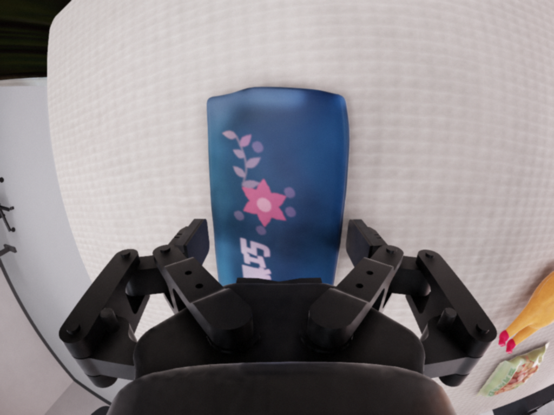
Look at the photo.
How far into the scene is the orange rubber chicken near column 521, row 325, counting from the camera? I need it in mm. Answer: 120
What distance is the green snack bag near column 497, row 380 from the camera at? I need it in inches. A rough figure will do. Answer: 6
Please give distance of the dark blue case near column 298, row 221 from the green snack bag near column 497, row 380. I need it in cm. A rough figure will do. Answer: 33
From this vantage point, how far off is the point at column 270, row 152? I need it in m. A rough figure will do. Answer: 0.13
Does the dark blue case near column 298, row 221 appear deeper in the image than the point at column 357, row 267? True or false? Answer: true
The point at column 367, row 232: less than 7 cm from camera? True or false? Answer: false
